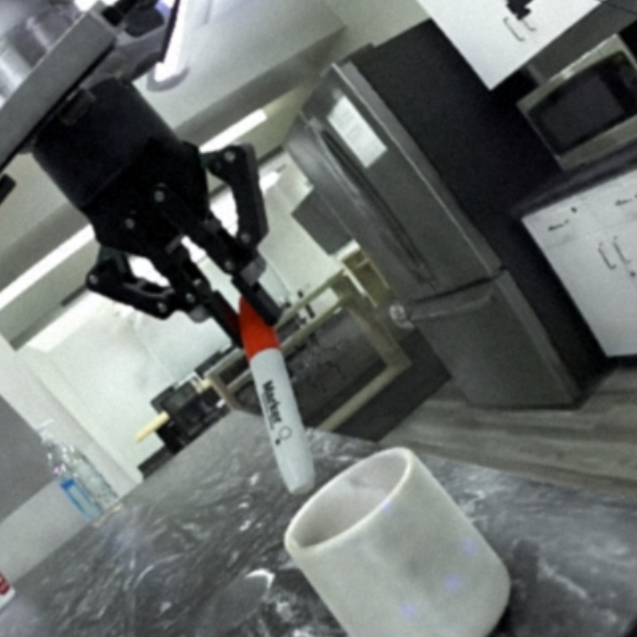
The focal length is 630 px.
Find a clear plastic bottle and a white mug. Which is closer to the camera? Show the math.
Clear plastic bottle: at (78, 491), depth ≈ 156.6 cm
White mug: at (354, 542), depth ≈ 30.1 cm
Depths: 30.1 < 156.6
Answer: white mug
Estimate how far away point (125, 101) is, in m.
0.33
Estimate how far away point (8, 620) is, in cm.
124.2
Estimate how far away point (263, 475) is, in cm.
96.1
